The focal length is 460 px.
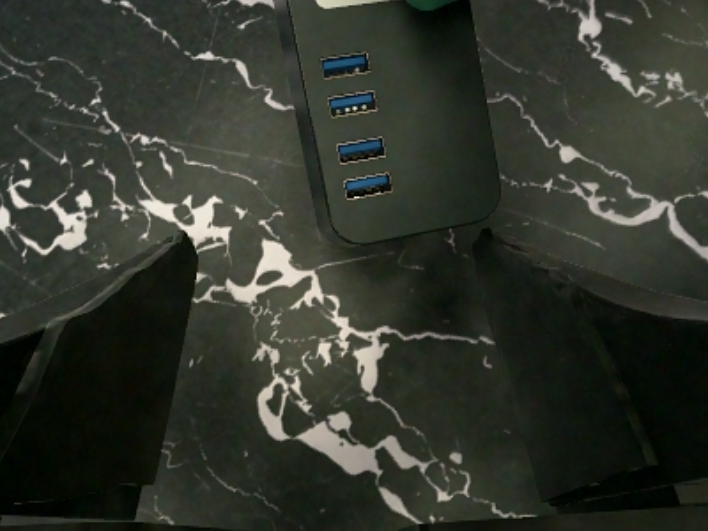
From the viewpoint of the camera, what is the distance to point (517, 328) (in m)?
0.122

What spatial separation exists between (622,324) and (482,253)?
0.064m

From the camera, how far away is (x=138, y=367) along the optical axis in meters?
0.107

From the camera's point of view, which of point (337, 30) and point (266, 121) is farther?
point (266, 121)

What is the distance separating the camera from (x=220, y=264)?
0.179 metres

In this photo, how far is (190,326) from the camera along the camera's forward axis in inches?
6.93

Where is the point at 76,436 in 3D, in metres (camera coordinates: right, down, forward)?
(-0.050, 0.031, 0.083)

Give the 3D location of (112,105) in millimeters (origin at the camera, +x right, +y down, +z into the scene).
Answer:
(-101, -67, 191)

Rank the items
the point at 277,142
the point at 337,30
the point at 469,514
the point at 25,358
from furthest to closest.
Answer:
1. the point at 277,142
2. the point at 469,514
3. the point at 337,30
4. the point at 25,358

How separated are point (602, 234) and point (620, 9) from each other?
0.318 feet

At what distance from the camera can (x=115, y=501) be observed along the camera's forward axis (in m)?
0.103

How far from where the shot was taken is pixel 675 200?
179mm

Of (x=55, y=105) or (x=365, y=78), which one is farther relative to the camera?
(x=55, y=105)

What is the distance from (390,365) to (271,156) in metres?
0.095

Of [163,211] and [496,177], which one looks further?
[163,211]

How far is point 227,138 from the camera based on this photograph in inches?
7.38

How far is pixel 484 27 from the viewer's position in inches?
7.58

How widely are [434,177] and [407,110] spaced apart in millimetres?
19

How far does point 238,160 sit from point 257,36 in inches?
2.19

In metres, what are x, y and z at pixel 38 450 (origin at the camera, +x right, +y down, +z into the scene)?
(-0.050, 0.029, 0.072)

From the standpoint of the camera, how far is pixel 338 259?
0.179 metres

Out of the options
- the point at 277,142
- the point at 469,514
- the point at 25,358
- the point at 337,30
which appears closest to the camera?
the point at 25,358

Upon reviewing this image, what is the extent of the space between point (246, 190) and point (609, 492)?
151 millimetres
